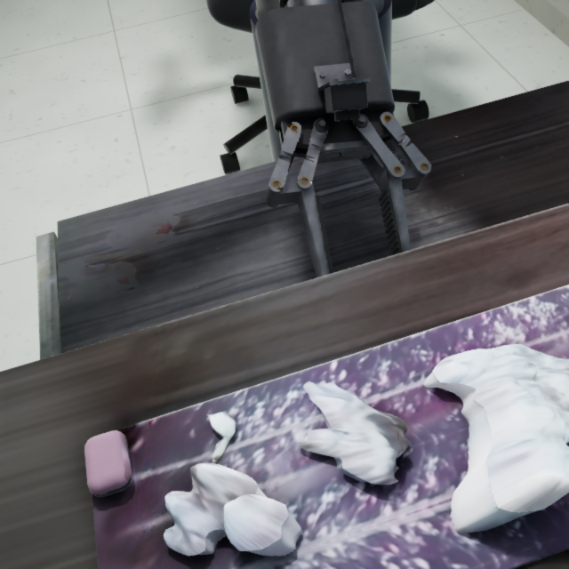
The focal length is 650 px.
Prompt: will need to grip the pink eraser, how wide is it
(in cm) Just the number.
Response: 2.0

